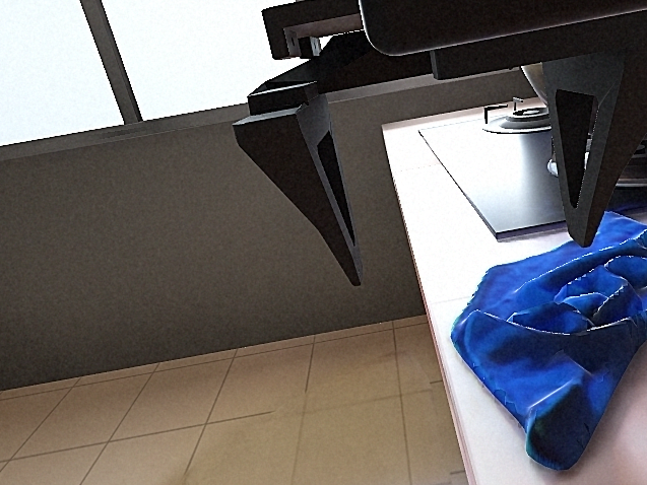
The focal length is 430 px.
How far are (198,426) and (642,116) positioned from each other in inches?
61.05

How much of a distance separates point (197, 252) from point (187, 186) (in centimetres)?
24.4

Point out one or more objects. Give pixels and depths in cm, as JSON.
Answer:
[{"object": "blue cloth", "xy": [546, 314], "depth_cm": 31.8}, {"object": "black gas stove", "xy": [506, 184], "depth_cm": 61.6}]

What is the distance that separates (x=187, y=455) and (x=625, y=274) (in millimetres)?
1338

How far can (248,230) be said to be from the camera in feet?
5.202

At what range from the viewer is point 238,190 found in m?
1.524

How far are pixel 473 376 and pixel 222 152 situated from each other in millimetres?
1299

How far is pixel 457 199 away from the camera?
632mm

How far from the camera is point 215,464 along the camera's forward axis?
52.43 inches

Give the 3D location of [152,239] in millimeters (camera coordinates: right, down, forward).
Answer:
(-563, -34, 1634)

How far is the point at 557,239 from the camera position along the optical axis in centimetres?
45.4

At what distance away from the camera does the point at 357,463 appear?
1193 millimetres

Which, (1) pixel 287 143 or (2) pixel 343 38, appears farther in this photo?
(2) pixel 343 38

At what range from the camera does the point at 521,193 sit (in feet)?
1.873

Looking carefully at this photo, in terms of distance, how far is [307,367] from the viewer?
1.585 meters

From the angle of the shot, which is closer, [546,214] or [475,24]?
[475,24]

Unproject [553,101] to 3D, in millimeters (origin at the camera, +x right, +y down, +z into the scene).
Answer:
(95, -58, 158)
